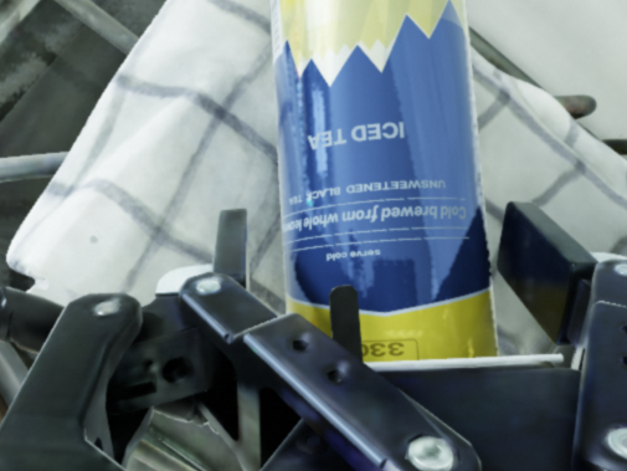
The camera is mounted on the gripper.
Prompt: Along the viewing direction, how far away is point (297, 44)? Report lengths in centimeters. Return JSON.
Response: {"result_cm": 15.7}

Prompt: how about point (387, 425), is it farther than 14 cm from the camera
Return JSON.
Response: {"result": false}

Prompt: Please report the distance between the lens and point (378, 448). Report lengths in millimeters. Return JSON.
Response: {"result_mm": 75}

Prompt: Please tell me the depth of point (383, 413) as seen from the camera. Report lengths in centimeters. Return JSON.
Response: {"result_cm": 8.0}

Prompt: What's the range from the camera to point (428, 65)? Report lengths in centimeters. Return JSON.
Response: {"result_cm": 14.9}

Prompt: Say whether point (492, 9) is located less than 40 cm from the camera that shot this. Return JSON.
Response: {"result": true}

